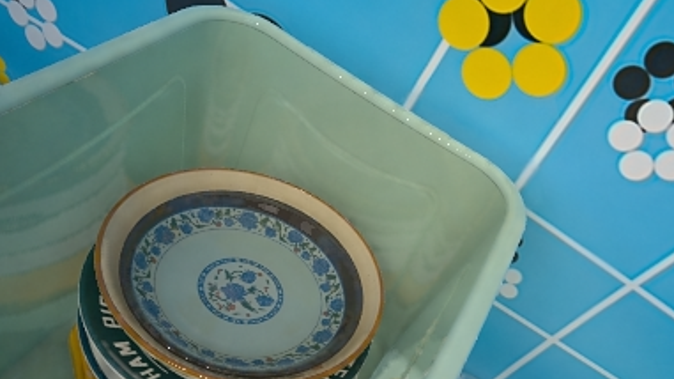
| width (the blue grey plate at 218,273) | 150 mm |
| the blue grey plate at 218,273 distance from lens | 403 mm |
